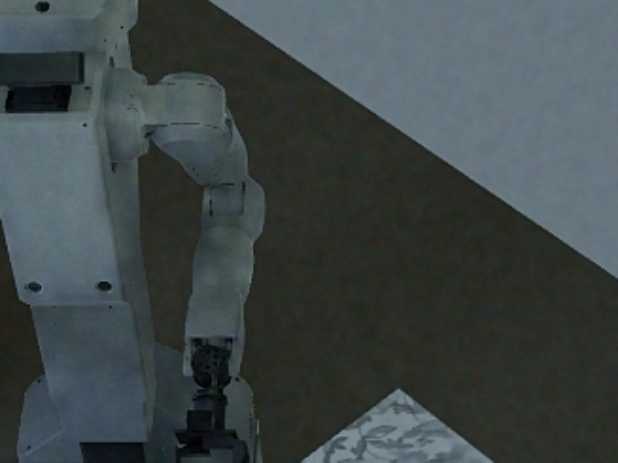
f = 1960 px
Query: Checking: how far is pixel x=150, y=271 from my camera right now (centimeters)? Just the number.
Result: 488
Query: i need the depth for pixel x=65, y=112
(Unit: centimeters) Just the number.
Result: 305
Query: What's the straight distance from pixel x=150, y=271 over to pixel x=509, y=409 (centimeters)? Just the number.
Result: 98
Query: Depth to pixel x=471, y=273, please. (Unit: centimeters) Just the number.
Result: 483
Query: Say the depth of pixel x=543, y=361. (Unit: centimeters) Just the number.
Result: 462
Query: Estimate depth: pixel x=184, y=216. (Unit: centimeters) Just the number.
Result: 501
